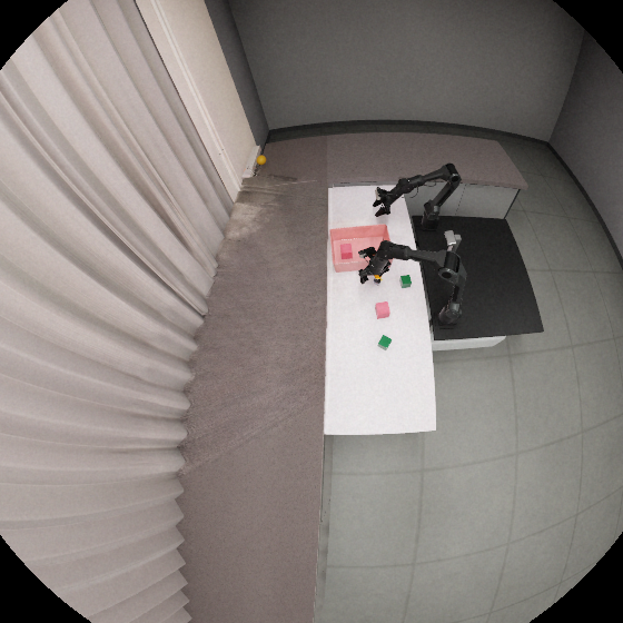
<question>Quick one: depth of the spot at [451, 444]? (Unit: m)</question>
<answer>~1.57 m.</answer>
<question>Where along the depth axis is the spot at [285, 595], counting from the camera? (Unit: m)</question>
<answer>~0.70 m.</answer>
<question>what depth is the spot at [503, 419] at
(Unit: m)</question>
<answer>~1.55 m.</answer>
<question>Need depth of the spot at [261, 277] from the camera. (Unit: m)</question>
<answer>~1.35 m.</answer>
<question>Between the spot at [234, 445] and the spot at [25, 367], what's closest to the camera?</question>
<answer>The spot at [25, 367].</answer>
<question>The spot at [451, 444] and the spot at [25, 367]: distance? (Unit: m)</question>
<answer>~2.24 m.</answer>
